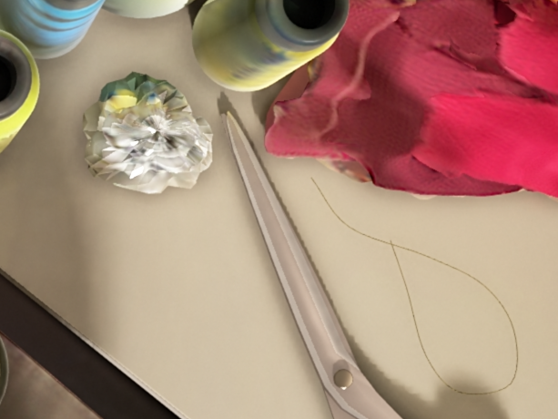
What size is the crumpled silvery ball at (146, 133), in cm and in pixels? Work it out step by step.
Real size ≈ 5.9 cm
Edge pixels: (82, 117), (211, 149)
Apparent size = sqrt((211 - 82)^2 + (149 - 117)^2) = 133 px
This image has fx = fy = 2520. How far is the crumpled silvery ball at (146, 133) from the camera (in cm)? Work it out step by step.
Distance = focal length * real size / apparent size = 2520 * 5.9 / 133 = 111.8 cm
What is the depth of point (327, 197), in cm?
115.1
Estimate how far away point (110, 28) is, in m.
1.14
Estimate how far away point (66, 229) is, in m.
1.13
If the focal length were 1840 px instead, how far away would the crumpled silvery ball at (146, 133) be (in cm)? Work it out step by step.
Distance = focal length * real size / apparent size = 1840 * 5.9 / 133 = 81.6 cm
